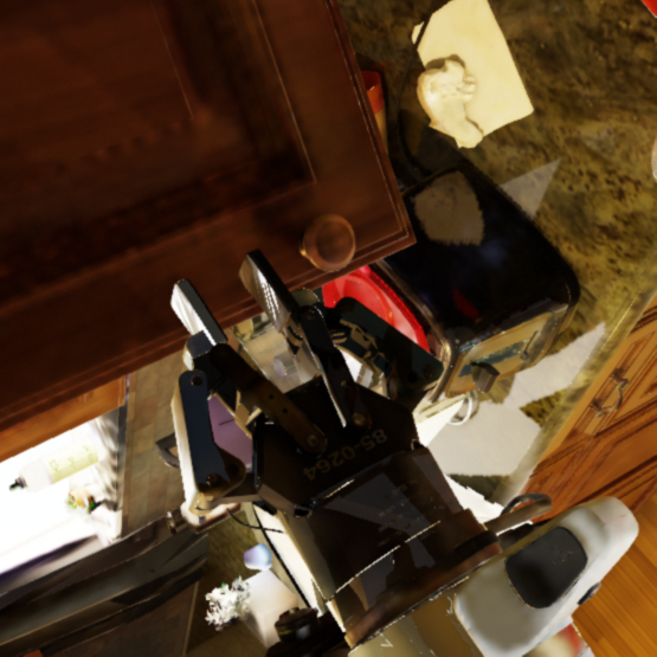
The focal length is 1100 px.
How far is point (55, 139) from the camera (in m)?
0.534
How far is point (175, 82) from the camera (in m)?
0.561
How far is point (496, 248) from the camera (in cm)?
128.2
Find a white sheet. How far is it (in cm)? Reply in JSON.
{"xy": [456, 31], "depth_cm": 129.2}
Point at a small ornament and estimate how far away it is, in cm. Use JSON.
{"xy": [82, 503], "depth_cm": 239.1}
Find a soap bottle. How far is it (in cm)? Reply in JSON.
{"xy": [92, 453], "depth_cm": 225.7}
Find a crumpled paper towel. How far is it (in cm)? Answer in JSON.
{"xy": [435, 94], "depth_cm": 132.6}
